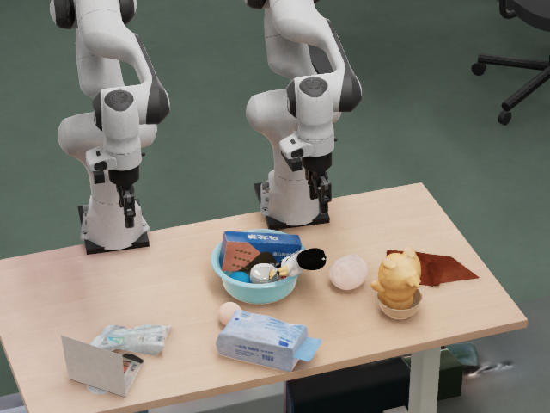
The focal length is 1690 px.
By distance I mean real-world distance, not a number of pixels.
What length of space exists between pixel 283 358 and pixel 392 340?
0.301 m

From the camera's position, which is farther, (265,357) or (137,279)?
(137,279)

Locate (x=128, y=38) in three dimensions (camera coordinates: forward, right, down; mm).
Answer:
(4147, -359, -412)

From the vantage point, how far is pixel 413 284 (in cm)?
420.3

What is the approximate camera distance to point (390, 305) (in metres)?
4.291

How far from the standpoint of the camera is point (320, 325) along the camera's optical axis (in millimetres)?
4304

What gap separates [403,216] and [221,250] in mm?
579

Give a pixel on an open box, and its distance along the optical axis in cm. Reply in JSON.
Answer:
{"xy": [88, 359], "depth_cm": 406.6}

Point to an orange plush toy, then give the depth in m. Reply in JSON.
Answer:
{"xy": [403, 266], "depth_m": 4.217}

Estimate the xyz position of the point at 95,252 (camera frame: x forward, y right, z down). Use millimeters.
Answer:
(4544, -481, 123)

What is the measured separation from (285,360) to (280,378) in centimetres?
5.3

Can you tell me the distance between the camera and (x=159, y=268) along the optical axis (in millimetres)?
4498

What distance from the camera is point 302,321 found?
170.01 inches

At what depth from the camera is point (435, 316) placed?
4332mm

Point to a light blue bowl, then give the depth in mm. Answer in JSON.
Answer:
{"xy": [247, 295], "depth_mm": 4342}

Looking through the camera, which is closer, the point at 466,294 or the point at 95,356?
the point at 95,356

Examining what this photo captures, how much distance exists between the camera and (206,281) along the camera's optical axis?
445.0cm

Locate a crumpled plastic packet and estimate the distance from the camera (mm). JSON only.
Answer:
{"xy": [113, 334], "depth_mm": 4224}

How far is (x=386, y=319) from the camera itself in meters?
4.322

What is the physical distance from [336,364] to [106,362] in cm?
57.4

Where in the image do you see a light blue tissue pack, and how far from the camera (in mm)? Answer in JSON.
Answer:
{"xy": [272, 333], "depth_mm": 4143}
